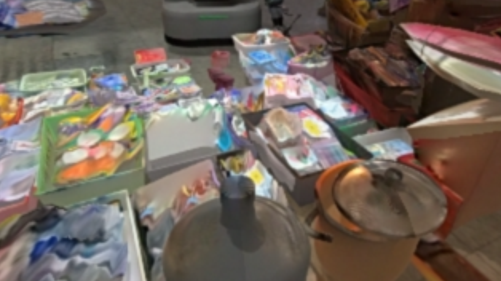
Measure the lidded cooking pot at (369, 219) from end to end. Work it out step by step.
Real size ≈ 35.2 cm
Edges: (324, 269), (410, 164)
Size in pixels = √((410 - 324)² + (269 - 164)²) = 136 px
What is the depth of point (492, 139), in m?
0.862
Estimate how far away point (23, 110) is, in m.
1.502
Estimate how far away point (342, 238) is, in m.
0.869
